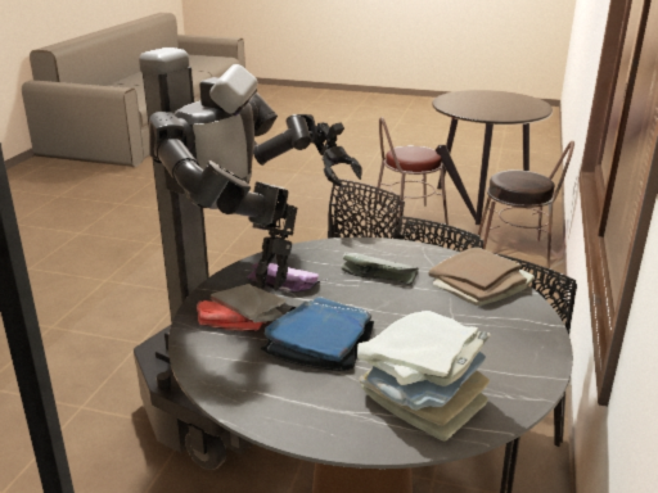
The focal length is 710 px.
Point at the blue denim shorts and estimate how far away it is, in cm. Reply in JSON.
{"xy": [316, 338], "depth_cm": 208.6}
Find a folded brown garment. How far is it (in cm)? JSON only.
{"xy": [454, 271], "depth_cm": 246.5}
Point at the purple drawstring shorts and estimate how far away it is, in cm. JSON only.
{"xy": [294, 276], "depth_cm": 240.0}
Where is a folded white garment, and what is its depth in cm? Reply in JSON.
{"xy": [435, 340], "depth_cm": 187.7}
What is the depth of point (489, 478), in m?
2.694
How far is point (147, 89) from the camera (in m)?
2.383
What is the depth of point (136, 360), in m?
2.871
